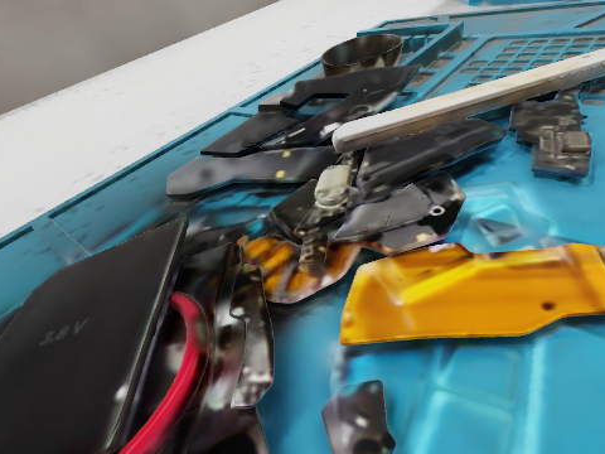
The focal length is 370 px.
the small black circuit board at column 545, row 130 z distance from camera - 9.4 centimetres
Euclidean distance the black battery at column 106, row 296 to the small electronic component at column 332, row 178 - 5.4 centimetres
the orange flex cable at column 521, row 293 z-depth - 5.9 centimetres
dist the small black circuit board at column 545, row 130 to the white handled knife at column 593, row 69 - 3.1 centimetres
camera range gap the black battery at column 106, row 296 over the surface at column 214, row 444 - 2.3 centimetres
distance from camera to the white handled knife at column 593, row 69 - 10.3 centimetres
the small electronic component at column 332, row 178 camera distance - 8.8 centimetres
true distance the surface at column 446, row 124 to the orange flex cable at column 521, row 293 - 5.9 centimetres
